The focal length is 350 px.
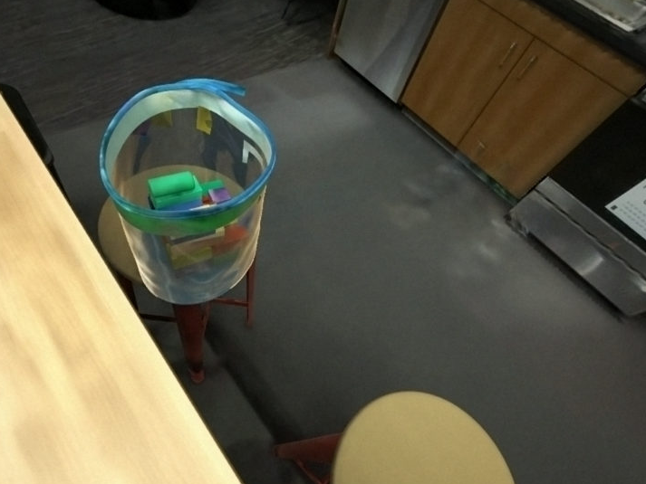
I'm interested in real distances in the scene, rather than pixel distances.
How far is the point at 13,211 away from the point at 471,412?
1555 millimetres

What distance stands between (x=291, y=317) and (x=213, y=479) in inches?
45.98

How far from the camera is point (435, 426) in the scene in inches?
25.12

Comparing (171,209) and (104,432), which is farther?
(171,209)

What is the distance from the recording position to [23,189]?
0.362m

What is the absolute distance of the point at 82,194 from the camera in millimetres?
1494

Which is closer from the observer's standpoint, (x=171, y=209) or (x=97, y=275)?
(x=97, y=275)

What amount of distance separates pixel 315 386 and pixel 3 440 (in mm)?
1141

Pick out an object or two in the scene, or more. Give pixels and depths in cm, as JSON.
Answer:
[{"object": "green cylinder", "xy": [159, 188], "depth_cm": 56.9}]

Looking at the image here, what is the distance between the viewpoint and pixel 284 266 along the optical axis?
1548mm

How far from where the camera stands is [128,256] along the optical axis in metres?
0.670

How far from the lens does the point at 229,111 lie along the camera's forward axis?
0.636 metres

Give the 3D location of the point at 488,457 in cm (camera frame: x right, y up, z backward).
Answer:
(29.7, -39.6, -63.2)

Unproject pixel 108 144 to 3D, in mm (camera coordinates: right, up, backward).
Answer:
(-315, 139, -496)

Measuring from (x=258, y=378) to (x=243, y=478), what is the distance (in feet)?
1.055

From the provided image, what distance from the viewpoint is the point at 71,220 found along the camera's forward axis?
0.356m

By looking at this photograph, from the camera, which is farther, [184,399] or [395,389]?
[395,389]

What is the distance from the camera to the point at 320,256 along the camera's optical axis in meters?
1.628
